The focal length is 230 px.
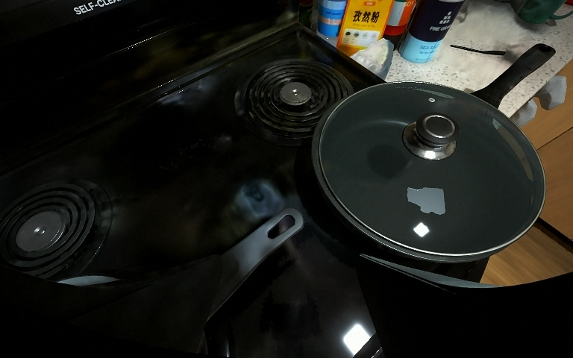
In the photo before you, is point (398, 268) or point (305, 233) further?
point (305, 233)

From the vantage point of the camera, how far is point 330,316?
284mm

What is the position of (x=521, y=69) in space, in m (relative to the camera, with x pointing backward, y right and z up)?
(-0.361, 0.363, 0.169)

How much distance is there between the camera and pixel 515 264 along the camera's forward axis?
3.808 ft

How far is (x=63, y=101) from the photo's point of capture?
0.38 m

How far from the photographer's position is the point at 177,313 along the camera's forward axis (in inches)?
3.16

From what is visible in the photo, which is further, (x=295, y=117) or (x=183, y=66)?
(x=183, y=66)

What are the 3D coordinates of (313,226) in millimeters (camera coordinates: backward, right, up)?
(-336, 39, -68)

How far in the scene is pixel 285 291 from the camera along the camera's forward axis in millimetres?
297

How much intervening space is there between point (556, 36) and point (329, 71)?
675 mm

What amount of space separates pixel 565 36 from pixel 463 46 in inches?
11.28

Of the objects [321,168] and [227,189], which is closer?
[321,168]

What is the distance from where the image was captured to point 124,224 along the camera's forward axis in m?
0.34

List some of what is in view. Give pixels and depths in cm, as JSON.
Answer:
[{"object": "salt canister", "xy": [437, 24], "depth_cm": 50.4}, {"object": "glass lid", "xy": [451, 139], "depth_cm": 25.4}, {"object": "saucepan", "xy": [231, 274], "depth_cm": 21.5}, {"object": "black frying pan", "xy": [326, 193], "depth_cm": 27.4}]

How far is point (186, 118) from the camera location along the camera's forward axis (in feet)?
1.43

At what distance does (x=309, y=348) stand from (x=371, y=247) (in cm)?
14.5

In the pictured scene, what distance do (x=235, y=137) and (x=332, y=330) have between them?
32.2 centimetres

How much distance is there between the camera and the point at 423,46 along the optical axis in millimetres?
547
